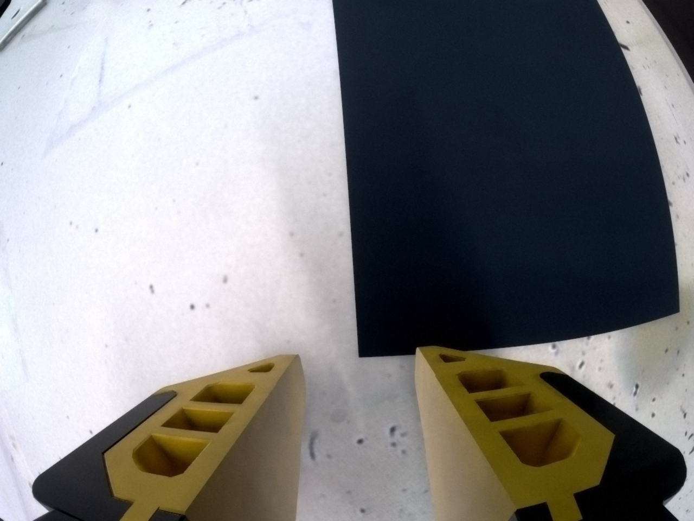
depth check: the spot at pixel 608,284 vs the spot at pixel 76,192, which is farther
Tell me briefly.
The spot at pixel 76,192.
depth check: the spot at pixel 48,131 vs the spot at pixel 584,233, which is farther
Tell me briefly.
The spot at pixel 48,131.
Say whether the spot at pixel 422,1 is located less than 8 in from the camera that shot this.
yes
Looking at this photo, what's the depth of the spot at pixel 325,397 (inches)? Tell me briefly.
5.1 in.
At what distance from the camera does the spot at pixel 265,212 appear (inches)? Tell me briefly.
5.4 in, roughly.
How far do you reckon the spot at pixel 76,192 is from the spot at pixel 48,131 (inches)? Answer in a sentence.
My estimate is 2.3 in.
